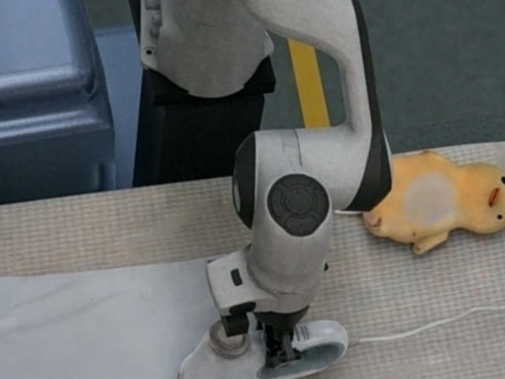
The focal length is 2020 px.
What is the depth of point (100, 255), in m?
2.634
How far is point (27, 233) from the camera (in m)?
2.633
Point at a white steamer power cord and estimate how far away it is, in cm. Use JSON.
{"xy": [413, 331], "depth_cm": 259.9}
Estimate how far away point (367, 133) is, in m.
2.282
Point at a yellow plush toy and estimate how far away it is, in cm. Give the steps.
Position in the image: (424, 200)
Edges: (413, 154), (440, 243)
Apparent size = √((440 − 413)² + (243 − 154)²) = 93 px
Real size ≈ 12.5 cm
Depth = focal length × real size ÷ apparent size = 2020 × 12.5 ÷ 93 = 271.5 cm
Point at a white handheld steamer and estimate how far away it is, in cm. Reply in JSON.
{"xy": [204, 376], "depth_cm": 245.7}
